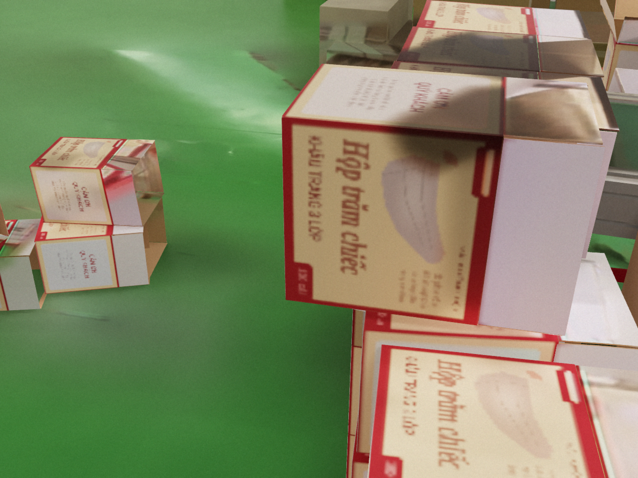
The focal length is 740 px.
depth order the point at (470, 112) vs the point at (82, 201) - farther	The point at (82, 201)
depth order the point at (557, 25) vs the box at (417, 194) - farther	The point at (557, 25)
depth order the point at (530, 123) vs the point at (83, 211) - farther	The point at (83, 211)
